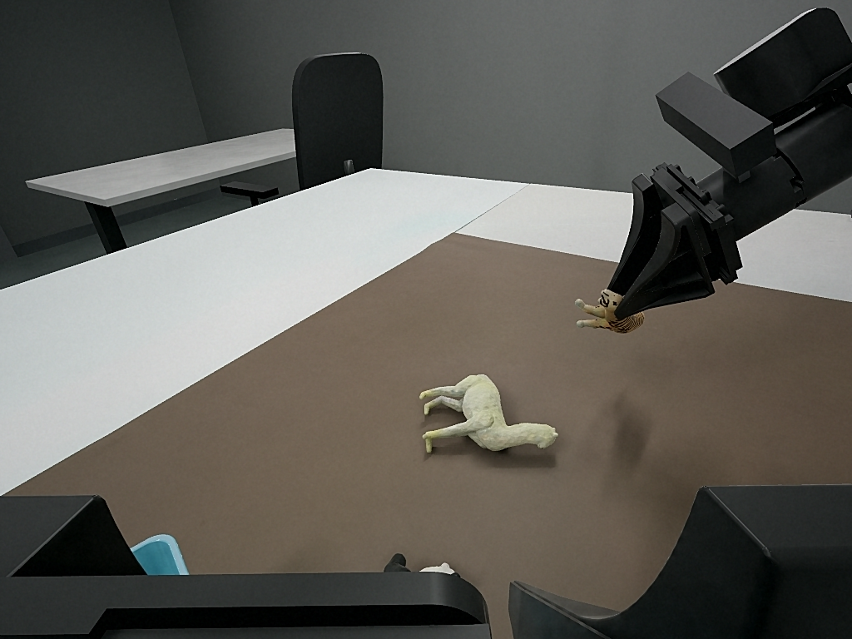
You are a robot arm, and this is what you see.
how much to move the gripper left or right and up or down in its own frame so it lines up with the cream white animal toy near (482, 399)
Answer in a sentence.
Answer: The alignment correction needed for the cream white animal toy near (482, 399) in the tool frame is 6.2 cm right and 10.3 cm down.
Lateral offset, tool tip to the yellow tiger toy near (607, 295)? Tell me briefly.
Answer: Looks like 17.2 cm right.
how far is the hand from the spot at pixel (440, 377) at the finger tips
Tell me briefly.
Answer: 44.6 cm away.
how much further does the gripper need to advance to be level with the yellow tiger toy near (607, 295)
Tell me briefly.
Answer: 30.3 cm along the approach axis.
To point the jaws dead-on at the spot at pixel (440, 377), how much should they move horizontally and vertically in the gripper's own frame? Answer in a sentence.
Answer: To line the gripper up with the spot at pixel (440, 377) in its own frame, it should move 2.3 cm right and 13.0 cm down.
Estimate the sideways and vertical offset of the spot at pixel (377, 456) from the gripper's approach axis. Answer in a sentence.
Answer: To line the gripper up with the spot at pixel (377, 456) in its own frame, it should move 4.7 cm left and 16.0 cm down.
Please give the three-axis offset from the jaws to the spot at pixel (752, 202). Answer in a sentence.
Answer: Head 24.5 cm right, 10.0 cm up and 24.2 cm forward.
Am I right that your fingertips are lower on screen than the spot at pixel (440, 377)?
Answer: Yes.
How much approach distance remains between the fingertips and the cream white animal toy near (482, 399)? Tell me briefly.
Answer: 31.8 cm.
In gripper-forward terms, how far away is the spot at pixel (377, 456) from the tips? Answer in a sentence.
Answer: I'd say 30.2 cm.
